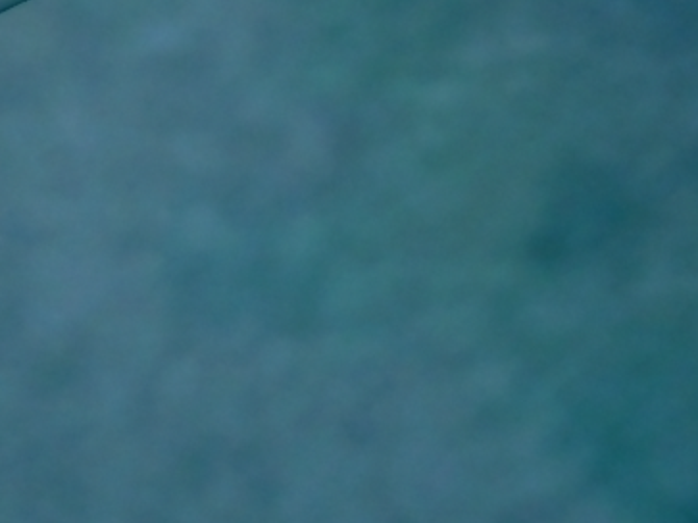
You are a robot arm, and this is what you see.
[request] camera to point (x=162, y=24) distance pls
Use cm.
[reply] It's 5.3 cm away.
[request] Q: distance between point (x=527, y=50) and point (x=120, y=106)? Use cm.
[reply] I'd say 1.4 cm.
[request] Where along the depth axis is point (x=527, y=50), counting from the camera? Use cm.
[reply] 5.6 cm.
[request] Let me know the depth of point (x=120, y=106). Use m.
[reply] The depth is 0.051 m.
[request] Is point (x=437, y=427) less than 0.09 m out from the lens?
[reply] Yes
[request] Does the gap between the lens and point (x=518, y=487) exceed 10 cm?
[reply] No
